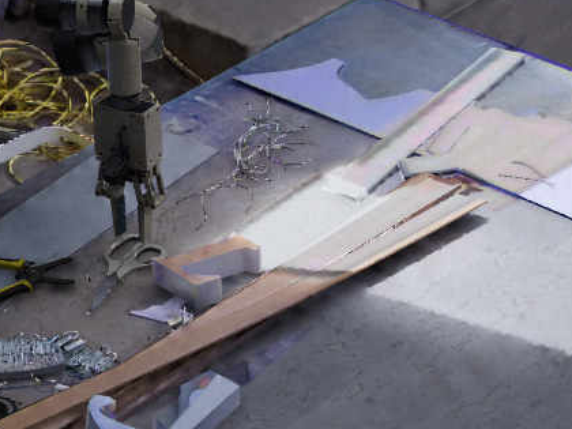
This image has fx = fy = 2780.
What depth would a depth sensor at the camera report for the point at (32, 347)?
351 cm
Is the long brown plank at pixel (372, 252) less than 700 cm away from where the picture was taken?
yes
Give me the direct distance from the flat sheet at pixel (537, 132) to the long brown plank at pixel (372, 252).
42 cm
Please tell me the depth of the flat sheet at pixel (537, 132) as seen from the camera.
396 cm
